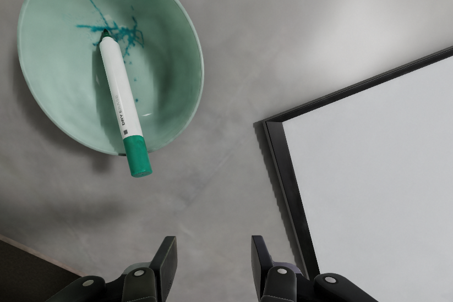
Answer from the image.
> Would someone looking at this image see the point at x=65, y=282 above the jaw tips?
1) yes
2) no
2
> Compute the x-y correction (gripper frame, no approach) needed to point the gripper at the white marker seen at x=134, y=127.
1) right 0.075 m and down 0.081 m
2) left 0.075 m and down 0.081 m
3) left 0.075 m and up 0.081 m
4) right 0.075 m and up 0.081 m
3
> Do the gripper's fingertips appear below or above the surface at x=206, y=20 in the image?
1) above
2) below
2
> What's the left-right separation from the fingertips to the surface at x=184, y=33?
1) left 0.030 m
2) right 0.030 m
1
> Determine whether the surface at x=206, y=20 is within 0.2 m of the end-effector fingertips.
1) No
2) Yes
1
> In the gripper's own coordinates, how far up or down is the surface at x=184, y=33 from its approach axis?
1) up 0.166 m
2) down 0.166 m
1
